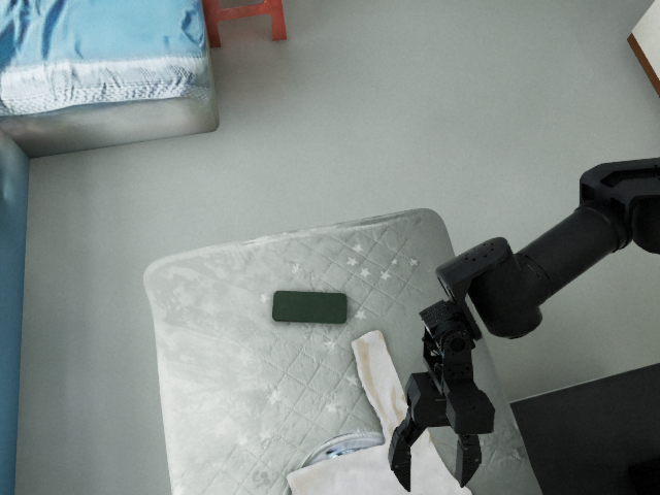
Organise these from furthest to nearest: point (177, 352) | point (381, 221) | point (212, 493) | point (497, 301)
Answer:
1. point (381, 221)
2. point (177, 352)
3. point (212, 493)
4. point (497, 301)

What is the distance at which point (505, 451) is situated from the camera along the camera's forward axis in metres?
0.94

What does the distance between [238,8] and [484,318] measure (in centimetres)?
179.4

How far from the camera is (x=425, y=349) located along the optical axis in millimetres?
712

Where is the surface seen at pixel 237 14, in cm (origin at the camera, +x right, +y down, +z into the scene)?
(-38.3, -96.4, 198.7)

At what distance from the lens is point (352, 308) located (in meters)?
1.03

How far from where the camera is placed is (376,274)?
106.6 centimetres

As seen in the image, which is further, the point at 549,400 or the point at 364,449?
the point at 549,400

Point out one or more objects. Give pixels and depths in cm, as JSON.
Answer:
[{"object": "dark green phone", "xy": [318, 310], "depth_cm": 101.7}, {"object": "red stool", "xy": [263, 8], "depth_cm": 198.4}]

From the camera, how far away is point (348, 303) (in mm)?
1037

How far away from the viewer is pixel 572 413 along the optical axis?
1.25 meters

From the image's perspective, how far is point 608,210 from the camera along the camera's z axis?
65.4 centimetres

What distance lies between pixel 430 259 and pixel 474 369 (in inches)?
10.03

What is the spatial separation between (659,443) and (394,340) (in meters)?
0.80

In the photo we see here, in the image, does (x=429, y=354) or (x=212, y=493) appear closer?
(x=429, y=354)

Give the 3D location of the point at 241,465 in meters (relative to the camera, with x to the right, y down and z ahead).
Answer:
(-0.167, 0.413, 0.907)

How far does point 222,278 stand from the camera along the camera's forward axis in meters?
1.05

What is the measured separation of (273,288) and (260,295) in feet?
0.11
